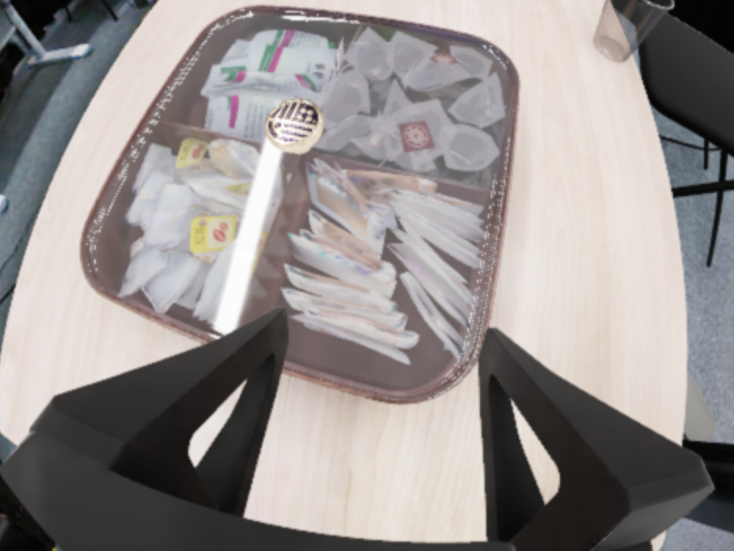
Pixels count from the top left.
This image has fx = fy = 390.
Q1. Measure the gap from the fingertips to the clear box lid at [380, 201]. Measure in mm. Tell me briefly.
A1. approx 110 millimetres

Q2. What's the remaining forward stroke to the clear cup in mm? Tell me briefly.
A2. Around 265 millimetres forward.

Q3. Ignoring left-right and up-down, how far ahead of the fingers along the gripper's axis is the point at [513, 251] in mm? Tell me briefly.
A3. 149 millimetres or so.

Q4. How far are the gripper fingertips from the point at [427, 438] in mm? Tell me briefly.
A4. About 149 millimetres straight-line.

Q5. Sideways, where's the point at [513, 251] compared to the fingertips in mm? Tell me briefly.
A5. Roughly 85 millimetres right.

Q6. how far left right up down to get on the clear cup
Measure in mm. Answer in a sentence.
A6. Go 217 millimetres right and 156 millimetres up.

Q7. Work out how much the end effector should move sideways and vertically to point at the point at [22, 379]. Measure in mm. Reply in plain English.
A7. 321 millimetres left and 139 millimetres down in the end effector's frame.

